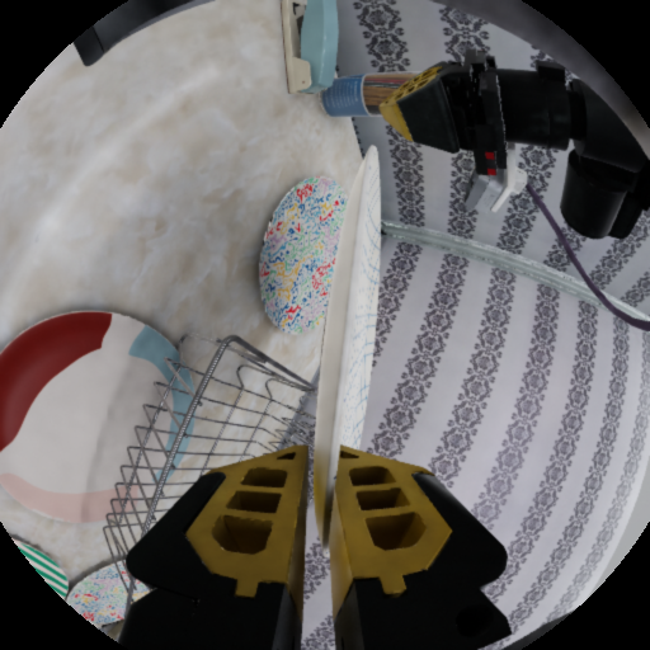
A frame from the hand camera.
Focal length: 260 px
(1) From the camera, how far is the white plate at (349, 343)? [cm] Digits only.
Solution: 5.1
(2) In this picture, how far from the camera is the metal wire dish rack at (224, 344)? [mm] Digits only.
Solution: 155
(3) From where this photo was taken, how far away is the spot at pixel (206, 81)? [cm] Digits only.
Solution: 15.0
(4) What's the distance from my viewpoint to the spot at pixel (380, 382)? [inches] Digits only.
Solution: 21.8
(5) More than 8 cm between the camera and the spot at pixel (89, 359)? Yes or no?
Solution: Yes
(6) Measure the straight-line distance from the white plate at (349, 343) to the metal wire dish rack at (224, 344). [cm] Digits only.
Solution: 12.4
